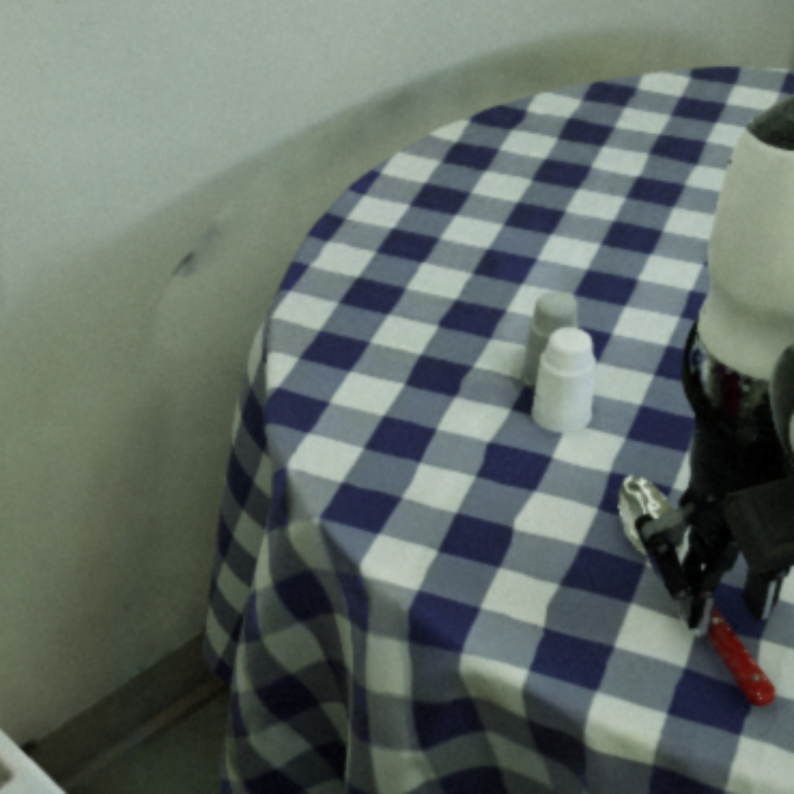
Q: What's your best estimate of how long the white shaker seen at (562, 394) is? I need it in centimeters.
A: It's about 7.9 cm long.
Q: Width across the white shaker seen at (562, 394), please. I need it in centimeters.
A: Around 4.0 cm, I'd say.
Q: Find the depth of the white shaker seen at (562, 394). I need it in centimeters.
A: Maybe 107.9 cm.
